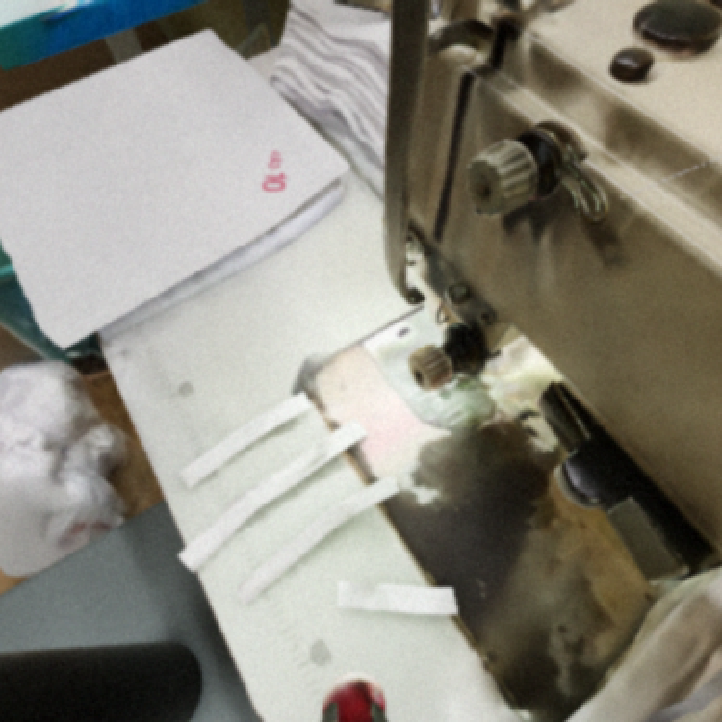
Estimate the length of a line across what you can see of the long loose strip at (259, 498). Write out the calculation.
Real span ≈ 13.8 cm
Opposite edges: (182, 560), (357, 421)
Apparent span = √((357 - 182)² + (560 - 421)²) = 223 px
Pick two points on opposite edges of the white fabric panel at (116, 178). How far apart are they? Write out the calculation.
Real span ≈ 29.7 cm
Opposite edges: (2, 245), (273, 87)
Apparent span = √((273 - 2)² + (245 - 87)²) = 314 px
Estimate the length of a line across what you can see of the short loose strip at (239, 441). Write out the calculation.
Real span ≈ 9.7 cm
Opposite edges: (183, 479), (305, 397)
Apparent span = √((305 - 183)² + (479 - 397)²) = 147 px
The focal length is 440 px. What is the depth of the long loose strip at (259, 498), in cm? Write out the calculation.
Depth = focal length × real span / apparent span = 440 × 13.8 / 223 = 27.2 cm
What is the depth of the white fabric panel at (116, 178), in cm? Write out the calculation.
Depth = focal length × real span / apparent span = 440 × 29.7 / 314 = 41.6 cm
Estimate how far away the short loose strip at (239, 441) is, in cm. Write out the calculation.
Depth = focal length × real span / apparent span = 440 × 9.7 / 147 = 29.0 cm
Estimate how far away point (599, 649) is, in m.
0.234
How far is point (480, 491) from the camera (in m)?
0.275
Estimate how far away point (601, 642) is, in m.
0.235
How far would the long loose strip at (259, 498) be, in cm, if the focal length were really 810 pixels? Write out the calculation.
Depth = focal length × real span / apparent span = 810 × 13.8 / 223 = 50.1 cm
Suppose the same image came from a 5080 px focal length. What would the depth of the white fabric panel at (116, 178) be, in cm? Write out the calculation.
Depth = focal length × real span / apparent span = 5080 × 29.7 / 314 = 480.5 cm
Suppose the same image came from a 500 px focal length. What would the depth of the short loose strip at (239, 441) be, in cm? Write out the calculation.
Depth = focal length × real span / apparent span = 500 × 9.7 / 147 = 33.0 cm
